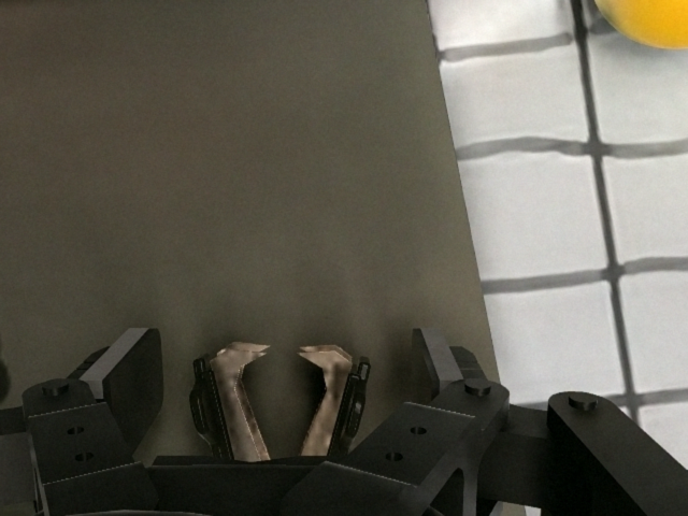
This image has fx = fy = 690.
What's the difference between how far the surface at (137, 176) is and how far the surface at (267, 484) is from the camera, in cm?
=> 9.8 cm
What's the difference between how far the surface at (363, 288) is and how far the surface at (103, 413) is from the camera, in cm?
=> 8.4 cm
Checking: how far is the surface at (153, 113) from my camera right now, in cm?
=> 20.2 cm
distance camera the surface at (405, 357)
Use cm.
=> 19.2 cm
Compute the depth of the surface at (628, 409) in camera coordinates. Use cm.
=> 20.2 cm
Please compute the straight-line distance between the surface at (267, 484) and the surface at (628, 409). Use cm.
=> 13.9 cm
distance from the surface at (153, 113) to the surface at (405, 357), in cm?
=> 10.2 cm
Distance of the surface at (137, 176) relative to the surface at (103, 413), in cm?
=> 10.3 cm
